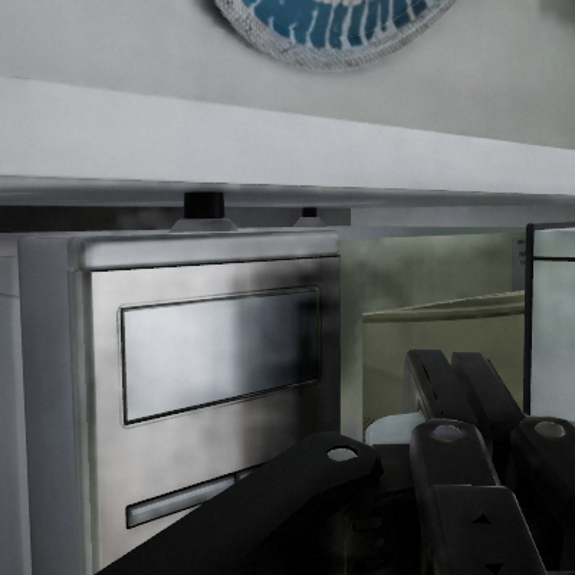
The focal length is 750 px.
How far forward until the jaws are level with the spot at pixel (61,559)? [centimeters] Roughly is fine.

1 cm or so.

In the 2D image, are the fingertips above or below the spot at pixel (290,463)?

In the 2D image, the fingertips are above the spot at pixel (290,463).

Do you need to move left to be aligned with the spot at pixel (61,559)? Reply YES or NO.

YES.

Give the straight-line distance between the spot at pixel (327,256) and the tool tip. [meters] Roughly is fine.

Estimated at 0.07 m.

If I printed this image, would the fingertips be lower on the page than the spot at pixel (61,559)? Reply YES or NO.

NO.

